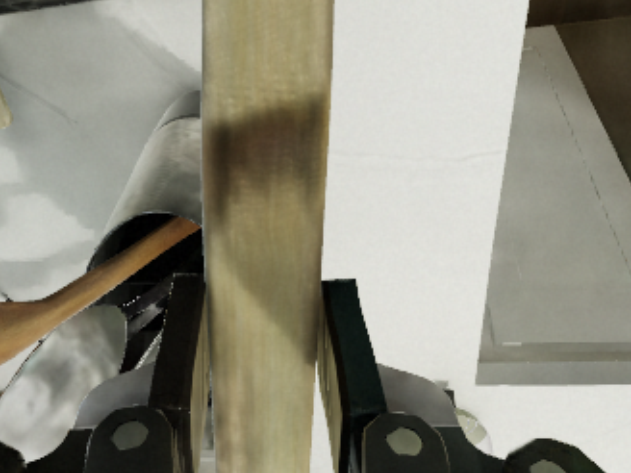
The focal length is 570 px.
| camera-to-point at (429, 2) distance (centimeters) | 32.9 |
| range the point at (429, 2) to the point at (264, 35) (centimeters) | 27.1 |
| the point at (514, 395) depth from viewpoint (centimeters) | 68.5 |
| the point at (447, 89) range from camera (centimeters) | 37.3 |
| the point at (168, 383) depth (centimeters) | 9.1 |
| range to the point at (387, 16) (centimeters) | 33.5 |
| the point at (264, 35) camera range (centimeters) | 8.8 |
